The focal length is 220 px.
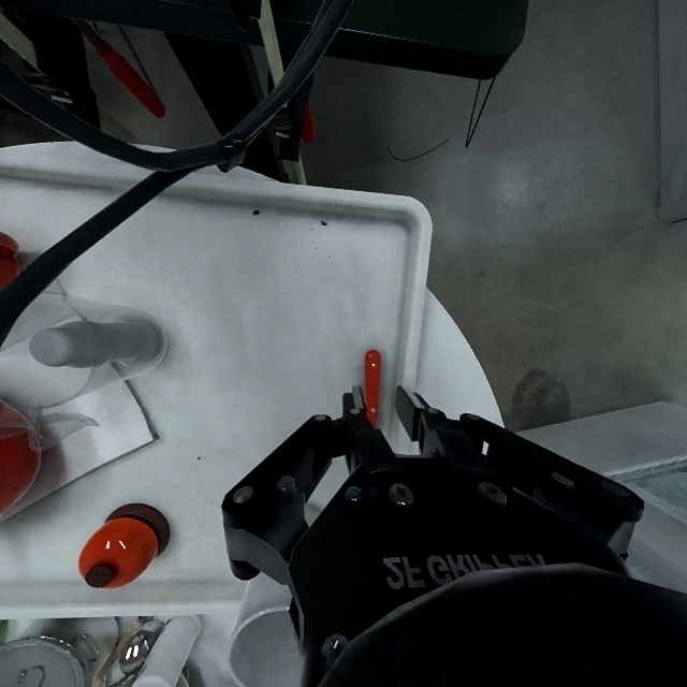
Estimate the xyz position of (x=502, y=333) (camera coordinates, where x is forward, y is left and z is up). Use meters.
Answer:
(1.022, -0.743, 0.048)

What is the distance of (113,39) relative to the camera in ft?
2.666

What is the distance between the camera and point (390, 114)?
900 millimetres

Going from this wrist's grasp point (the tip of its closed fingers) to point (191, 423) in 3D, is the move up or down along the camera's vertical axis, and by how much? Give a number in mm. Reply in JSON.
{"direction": "down", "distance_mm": 46}

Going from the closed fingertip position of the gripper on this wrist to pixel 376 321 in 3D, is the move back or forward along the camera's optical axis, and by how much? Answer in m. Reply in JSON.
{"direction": "forward", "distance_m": 0.078}

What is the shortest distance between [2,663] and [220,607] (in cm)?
21.0

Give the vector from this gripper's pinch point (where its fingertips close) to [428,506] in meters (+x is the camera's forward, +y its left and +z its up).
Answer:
(-0.097, 0.000, -0.008)

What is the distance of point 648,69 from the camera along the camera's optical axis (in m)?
0.951

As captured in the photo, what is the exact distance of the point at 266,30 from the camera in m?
0.146

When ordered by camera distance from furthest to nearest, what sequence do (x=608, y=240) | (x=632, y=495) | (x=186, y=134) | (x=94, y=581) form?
(x=608, y=240) > (x=186, y=134) > (x=94, y=581) > (x=632, y=495)

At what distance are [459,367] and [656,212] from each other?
1.642 meters

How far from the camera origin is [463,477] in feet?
0.220

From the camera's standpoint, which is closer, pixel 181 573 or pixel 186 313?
pixel 186 313

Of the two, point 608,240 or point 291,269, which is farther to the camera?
point 608,240

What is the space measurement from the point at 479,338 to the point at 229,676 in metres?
1.159

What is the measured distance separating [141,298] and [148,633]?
0.380 metres

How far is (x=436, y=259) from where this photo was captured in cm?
96.8

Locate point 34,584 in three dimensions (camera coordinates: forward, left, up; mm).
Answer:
(238, 336, -262)

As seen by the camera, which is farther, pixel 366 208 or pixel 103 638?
pixel 103 638

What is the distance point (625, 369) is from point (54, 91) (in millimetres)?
1910

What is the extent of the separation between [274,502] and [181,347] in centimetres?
22.1

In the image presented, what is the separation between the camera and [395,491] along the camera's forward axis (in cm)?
6.0

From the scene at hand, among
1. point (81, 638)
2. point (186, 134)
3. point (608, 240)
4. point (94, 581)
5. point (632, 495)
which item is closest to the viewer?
point (632, 495)

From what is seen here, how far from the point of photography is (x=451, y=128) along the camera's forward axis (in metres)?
0.921

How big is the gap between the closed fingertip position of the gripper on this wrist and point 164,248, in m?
0.253

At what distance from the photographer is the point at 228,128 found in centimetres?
32.9

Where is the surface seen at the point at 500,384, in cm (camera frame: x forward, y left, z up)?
(104.5, -75.0, -19.7)
